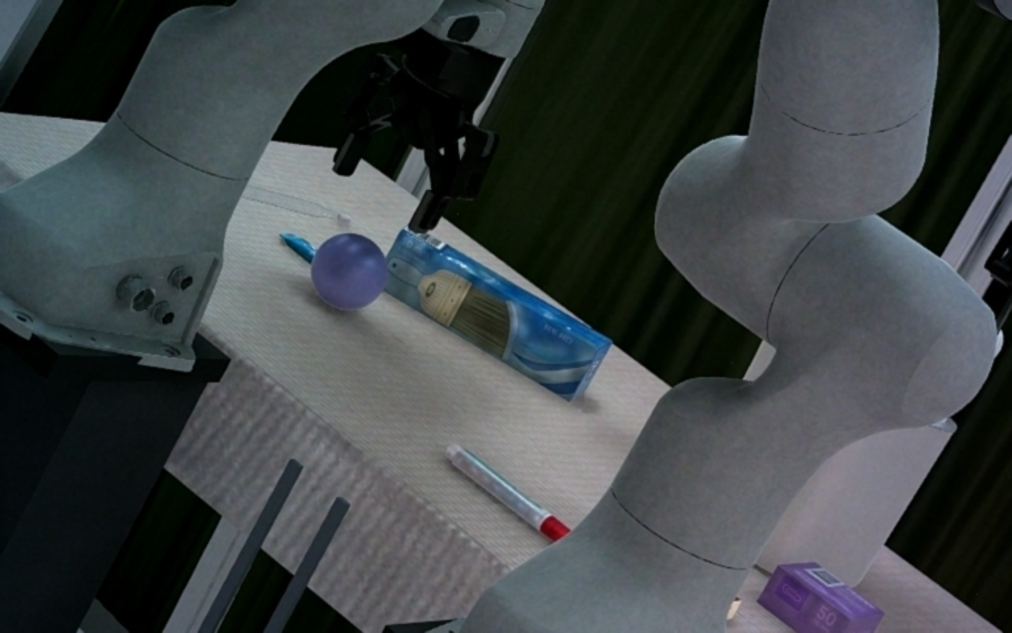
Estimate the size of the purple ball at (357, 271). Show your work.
Real size ≈ 6.3 cm
Edge pixels: (310, 271), (387, 271)
Apparent size = 387 - 310 = 77 px
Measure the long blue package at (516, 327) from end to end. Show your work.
Real size ≈ 20.6 cm
Edge pixels: (388, 253), (595, 373)
Apparent size = √((595 - 388)² + (373 - 253)²) = 239 px
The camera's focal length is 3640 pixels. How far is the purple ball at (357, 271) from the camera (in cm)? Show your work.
Depth = focal length · real size / apparent size = 3640 · 6.3 / 77 = 297.8 cm
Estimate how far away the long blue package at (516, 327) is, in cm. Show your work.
Depth = focal length · real size / apparent size = 3640 · 20.6 / 239 = 313.7 cm
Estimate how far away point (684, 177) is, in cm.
239.6
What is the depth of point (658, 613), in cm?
238.8
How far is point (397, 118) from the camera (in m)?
2.983
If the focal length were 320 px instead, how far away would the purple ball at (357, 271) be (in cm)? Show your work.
Depth = focal length · real size / apparent size = 320 · 6.3 / 77 = 26.2 cm
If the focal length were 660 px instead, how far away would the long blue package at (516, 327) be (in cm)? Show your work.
Depth = focal length · real size / apparent size = 660 · 20.6 / 239 = 56.9 cm
